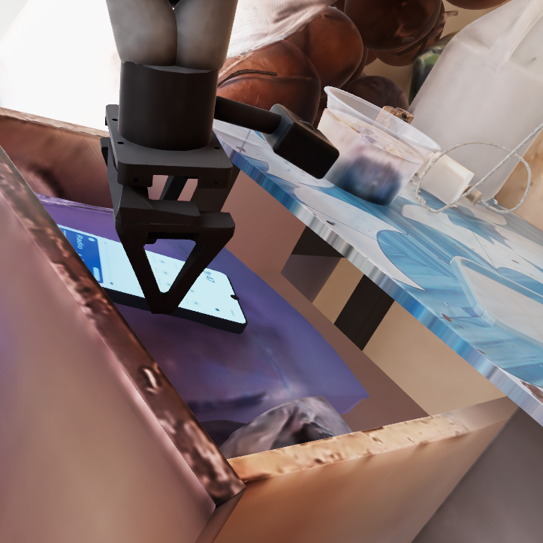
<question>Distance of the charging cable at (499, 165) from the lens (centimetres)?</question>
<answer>The depth is 62.3 centimetres.</answer>
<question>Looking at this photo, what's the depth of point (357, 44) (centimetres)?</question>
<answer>About 79.4 centimetres from the camera.</answer>
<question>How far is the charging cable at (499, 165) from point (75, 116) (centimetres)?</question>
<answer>Around 52.5 centimetres, point to point.</answer>
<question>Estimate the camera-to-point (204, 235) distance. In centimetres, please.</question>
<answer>It's about 38.7 centimetres away.</answer>
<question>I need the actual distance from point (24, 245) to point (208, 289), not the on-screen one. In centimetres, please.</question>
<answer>Roughly 18.6 centimetres.</answer>
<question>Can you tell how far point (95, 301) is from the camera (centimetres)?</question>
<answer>Depth: 29.5 centimetres.</answer>
